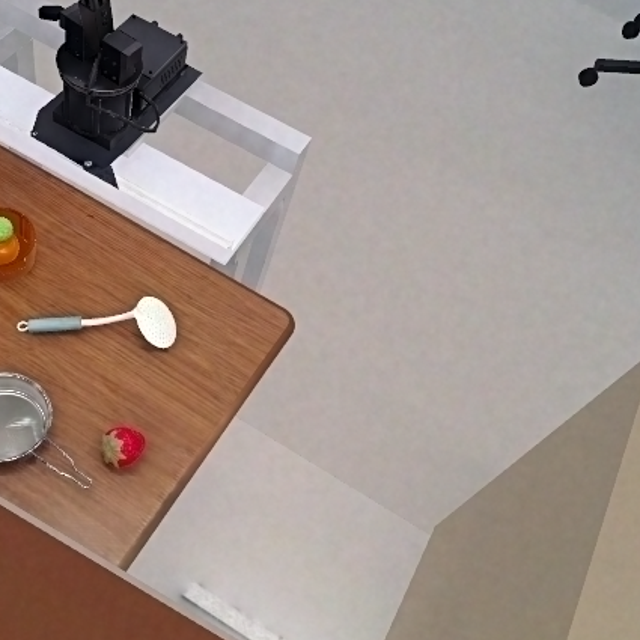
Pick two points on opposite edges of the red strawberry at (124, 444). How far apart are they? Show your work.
Real span ≈ 4.3 cm
Edge pixels: (103, 455), (143, 435)
Apparent span = √((143 - 103)² + (455 - 435)²) = 45 px
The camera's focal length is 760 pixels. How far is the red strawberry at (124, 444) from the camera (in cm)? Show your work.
Distance from the camera = focal length × real span / apparent span = 760 × 4.3 / 45 = 72.6 cm
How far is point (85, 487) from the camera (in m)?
0.72
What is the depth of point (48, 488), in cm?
73.8
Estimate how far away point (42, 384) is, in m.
0.79
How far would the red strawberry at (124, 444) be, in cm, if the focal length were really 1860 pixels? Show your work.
Distance from the camera = focal length × real span / apparent span = 1860 × 4.3 / 45 = 177.7 cm
